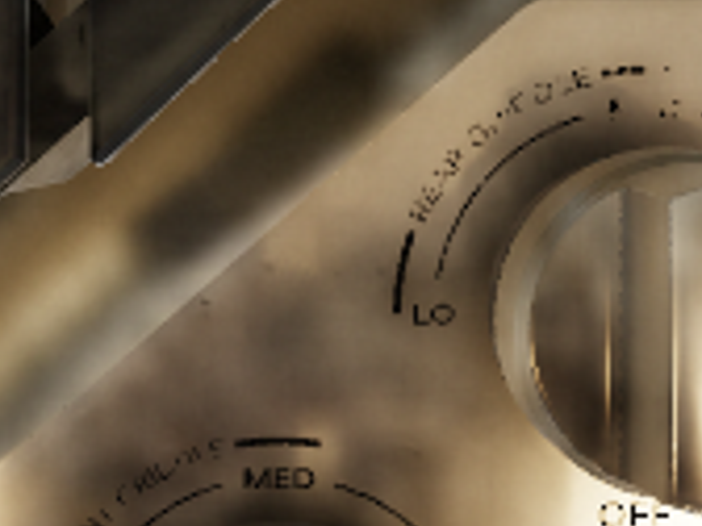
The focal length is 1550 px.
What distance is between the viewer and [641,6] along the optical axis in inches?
8.00

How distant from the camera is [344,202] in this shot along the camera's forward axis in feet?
0.669

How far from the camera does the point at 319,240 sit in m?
0.204

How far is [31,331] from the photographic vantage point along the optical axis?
0.212 m

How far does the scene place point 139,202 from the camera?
216 mm

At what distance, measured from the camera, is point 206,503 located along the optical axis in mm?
208

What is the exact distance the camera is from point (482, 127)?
20.4 cm

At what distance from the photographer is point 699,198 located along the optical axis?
0.552 feet

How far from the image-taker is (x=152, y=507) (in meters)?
0.207
